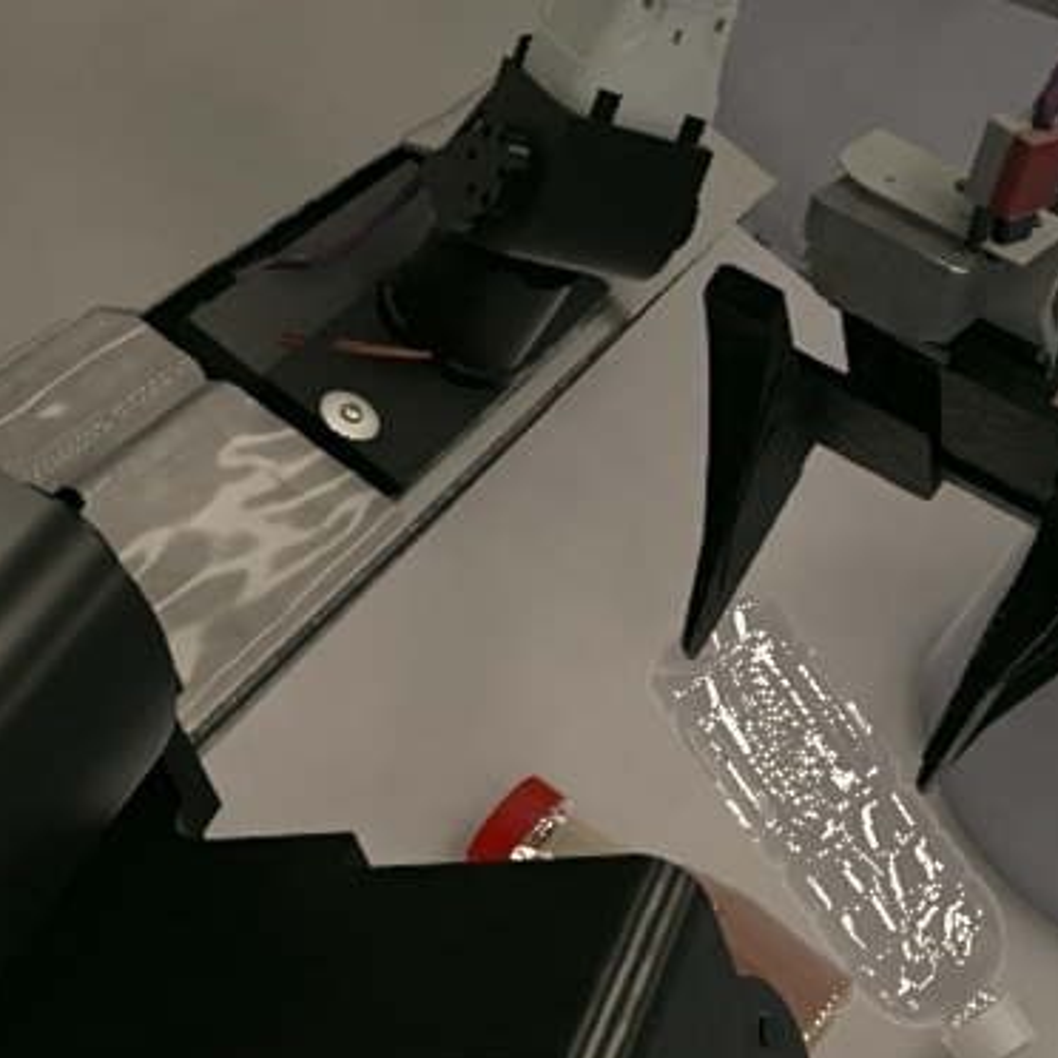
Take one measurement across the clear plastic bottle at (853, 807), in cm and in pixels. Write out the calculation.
Physical size ~ 6.3 cm
Edge pixels: (770, 865), (901, 774)
Size in pixels = sqrt((901 - 770)**2 + (865 - 774)**2) = 160 px
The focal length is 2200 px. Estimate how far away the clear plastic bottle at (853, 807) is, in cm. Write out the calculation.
Distance from the camera = focal length * physical size / size in pixels = 2200 * 6.3 / 160 = 86.6 cm
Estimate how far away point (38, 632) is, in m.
0.263
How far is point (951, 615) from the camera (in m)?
1.057
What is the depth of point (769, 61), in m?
1.136
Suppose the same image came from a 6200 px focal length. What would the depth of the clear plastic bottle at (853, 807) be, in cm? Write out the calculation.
Distance from the camera = focal length * physical size / size in pixels = 6200 * 6.3 / 160 = 244.1 cm
